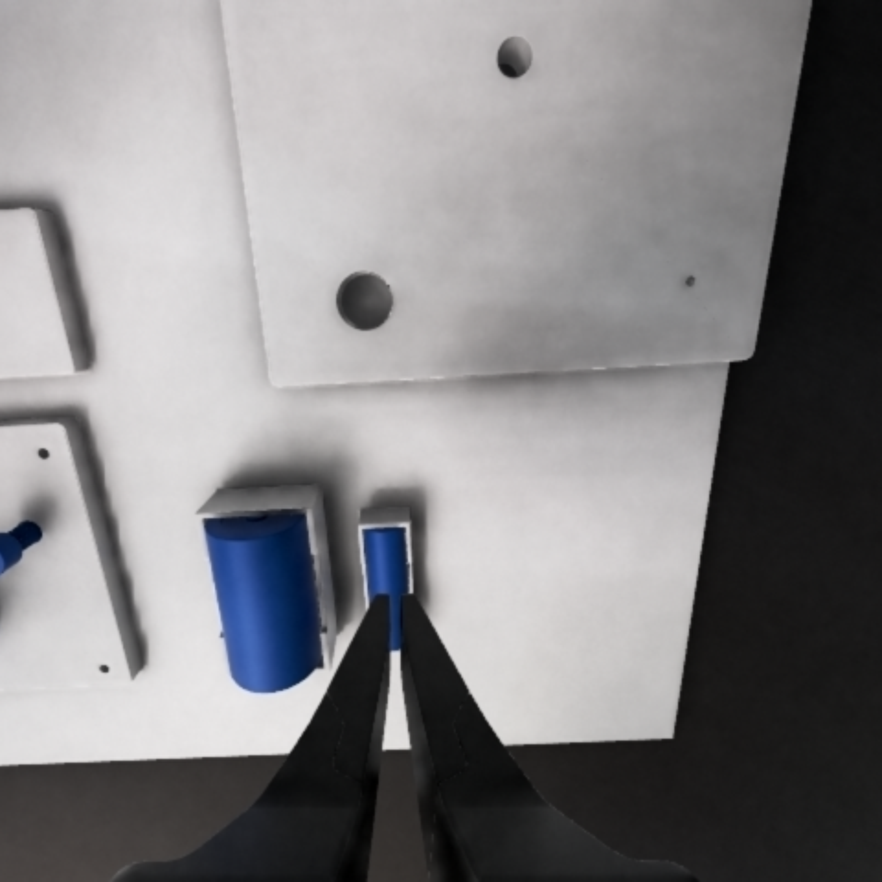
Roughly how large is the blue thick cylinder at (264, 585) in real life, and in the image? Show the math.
True size ≈ 5.9 cm
Edges: (254, 516), (280, 690)
Size in the image = √((280 - 254)² + (690 - 516)²) = 176 px
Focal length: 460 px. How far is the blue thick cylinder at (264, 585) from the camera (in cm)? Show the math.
Distance = focal length · true size / size in the image = 460 · 5.9 / 176 = 15.4 cm
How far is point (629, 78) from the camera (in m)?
0.121
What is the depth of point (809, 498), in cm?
17.6
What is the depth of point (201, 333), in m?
0.153
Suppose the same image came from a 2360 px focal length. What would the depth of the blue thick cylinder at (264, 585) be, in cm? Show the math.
Distance = focal length · true size / size in the image = 2360 · 5.9 / 176 = 79.1 cm
